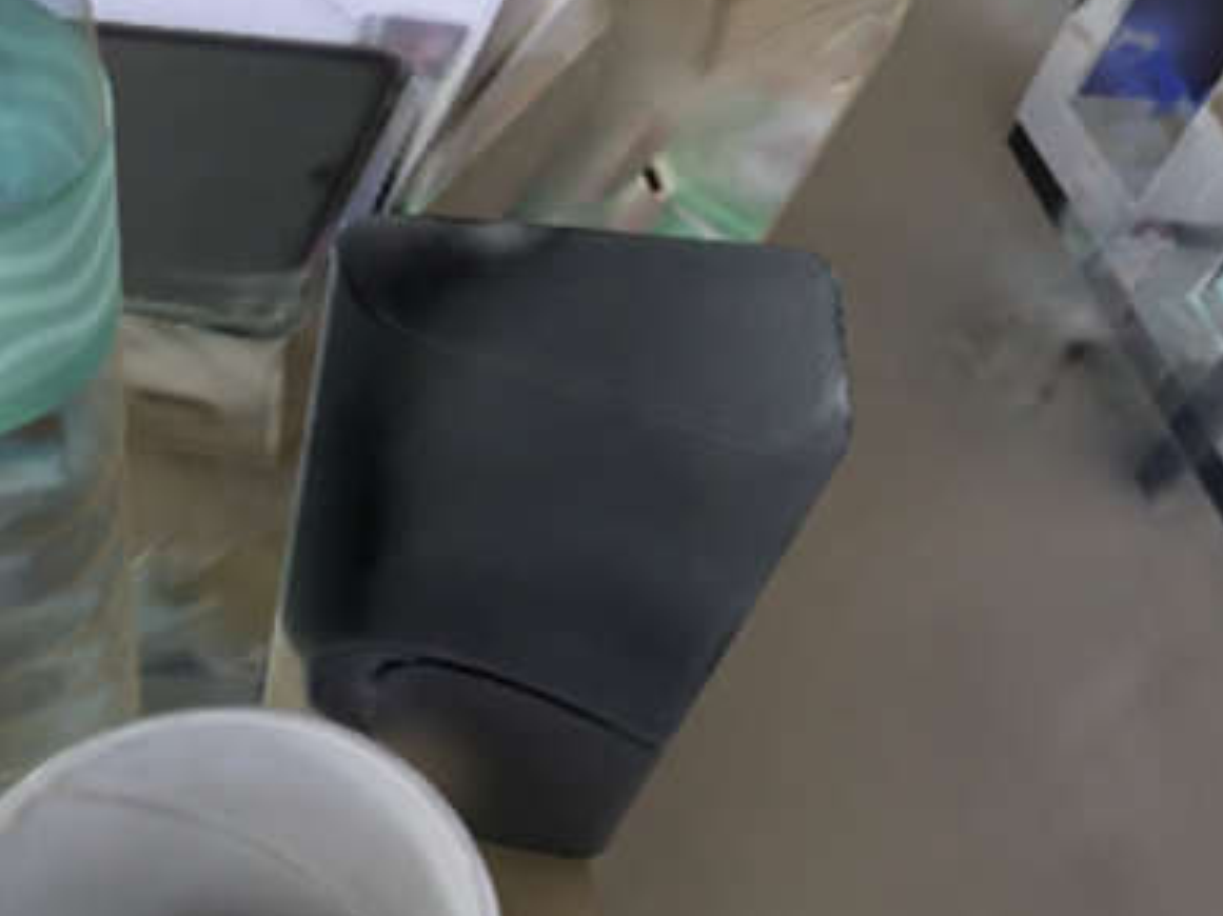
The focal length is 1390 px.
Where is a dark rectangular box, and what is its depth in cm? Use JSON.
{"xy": [507, 434], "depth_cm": 21.5}
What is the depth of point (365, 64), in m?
0.383
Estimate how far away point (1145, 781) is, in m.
1.401
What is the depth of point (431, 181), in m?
0.387
